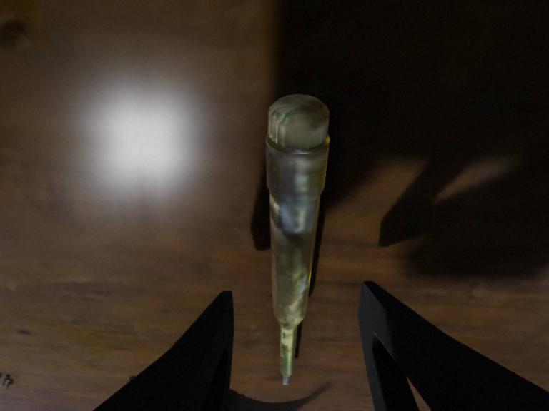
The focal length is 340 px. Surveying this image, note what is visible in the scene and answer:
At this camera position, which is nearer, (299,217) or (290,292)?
(299,217)

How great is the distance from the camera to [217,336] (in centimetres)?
7.6

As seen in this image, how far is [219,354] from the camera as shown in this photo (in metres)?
0.079

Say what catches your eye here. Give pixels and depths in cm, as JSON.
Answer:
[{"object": "yellow screwdriver", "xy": [294, 252], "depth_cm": 9.5}]

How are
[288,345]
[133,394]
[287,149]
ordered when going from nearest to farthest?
[133,394]
[287,149]
[288,345]

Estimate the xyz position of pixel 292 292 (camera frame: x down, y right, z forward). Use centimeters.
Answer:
(2.7, 0.5, 10.7)

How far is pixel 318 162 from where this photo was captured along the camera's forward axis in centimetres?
7.6

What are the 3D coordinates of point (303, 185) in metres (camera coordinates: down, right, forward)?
(-0.004, 0.007, 0.079)

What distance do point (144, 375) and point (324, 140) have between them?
58mm

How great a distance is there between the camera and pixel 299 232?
0.295ft

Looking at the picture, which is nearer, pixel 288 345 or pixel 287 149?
pixel 287 149

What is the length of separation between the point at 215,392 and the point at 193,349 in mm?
26

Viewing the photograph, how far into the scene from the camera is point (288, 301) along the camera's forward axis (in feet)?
0.364

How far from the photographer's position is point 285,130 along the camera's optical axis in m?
0.071

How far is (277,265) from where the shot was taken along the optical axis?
101mm

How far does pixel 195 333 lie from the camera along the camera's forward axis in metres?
0.072

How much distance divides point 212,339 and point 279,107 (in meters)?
0.050
